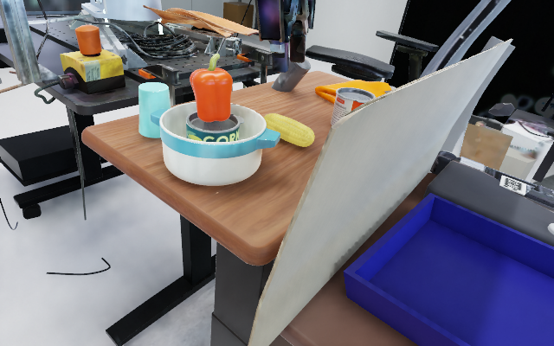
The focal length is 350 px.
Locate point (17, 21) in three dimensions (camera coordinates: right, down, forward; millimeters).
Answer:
(-426, -250, 583)

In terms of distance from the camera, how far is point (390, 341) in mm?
404

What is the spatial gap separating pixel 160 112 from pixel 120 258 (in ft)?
3.297

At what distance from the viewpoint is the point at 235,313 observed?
0.475 metres

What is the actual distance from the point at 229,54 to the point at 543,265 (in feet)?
2.516

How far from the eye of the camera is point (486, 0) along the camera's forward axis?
0.830 metres

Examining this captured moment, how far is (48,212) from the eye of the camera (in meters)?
1.424

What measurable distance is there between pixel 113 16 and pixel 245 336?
77.4 centimetres

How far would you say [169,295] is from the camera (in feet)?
3.620

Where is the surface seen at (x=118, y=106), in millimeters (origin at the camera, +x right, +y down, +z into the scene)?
(-275, -115, 614)

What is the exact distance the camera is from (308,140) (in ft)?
1.650

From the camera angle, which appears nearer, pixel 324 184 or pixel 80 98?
pixel 324 184

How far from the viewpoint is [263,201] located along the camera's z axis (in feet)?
1.296

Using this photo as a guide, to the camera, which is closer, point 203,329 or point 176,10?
point 176,10

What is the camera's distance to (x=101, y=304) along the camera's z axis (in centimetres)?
110.8

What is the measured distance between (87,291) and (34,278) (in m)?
0.188
